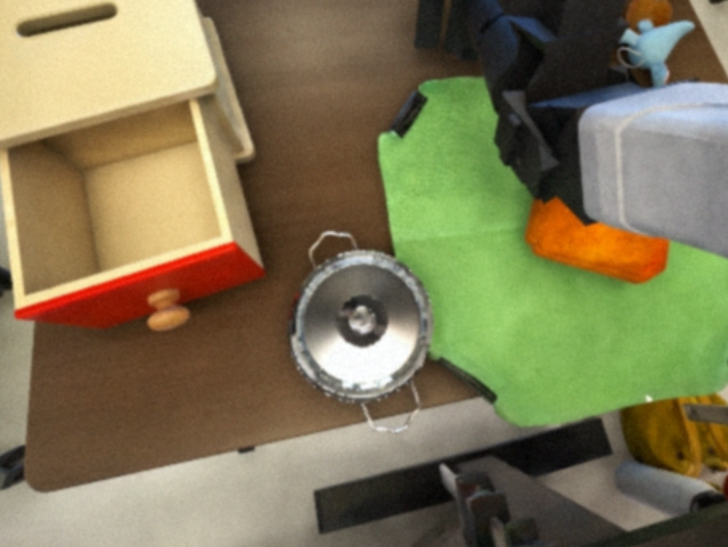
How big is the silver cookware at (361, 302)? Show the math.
True span ≈ 9.8 cm
Endpoints: (361, 250), (361, 398)
Span in pixels = 398 − 250 = 148 px
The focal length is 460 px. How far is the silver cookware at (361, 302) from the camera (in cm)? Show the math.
Depth = focal length × true span ÷ span in pixels = 460 × 9.8 ÷ 148 = 30.5 cm
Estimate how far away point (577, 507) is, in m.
0.526
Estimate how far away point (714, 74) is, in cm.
46.4
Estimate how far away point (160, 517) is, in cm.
86.4
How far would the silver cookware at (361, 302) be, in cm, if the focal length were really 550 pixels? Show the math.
Depth = focal length × true span ÷ span in pixels = 550 × 9.8 ÷ 148 = 36.4 cm
